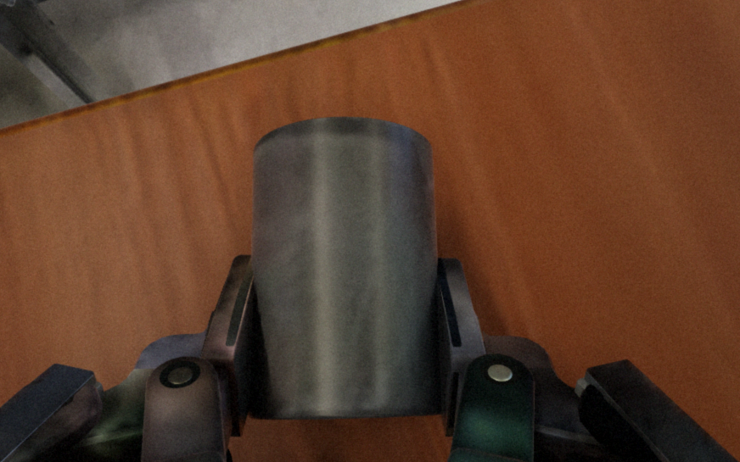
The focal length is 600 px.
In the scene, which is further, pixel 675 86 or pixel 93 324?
pixel 675 86

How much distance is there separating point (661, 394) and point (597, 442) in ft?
0.04

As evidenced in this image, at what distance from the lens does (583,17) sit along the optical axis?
0.20 meters

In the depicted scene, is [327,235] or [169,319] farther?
[169,319]

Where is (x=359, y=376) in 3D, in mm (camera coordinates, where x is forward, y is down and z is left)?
(114, 28, 2)

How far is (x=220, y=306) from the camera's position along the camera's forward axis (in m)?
0.12

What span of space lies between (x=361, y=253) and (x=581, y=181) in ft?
0.31

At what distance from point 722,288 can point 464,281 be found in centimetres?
9.4

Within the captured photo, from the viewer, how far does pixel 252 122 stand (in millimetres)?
192

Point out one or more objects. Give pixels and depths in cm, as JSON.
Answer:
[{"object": "grey cylinder", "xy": [361, 267], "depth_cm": 12.0}]

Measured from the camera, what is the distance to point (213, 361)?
10.9 centimetres

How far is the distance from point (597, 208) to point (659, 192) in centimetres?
2.0

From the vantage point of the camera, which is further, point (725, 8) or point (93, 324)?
point (725, 8)

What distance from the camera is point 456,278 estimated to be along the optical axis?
0.13 m

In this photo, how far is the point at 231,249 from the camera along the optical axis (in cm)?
18.1

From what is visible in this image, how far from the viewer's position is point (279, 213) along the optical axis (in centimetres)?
12.7

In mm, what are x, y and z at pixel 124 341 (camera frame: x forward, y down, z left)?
(174, 32, 71)

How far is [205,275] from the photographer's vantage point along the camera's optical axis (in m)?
0.18
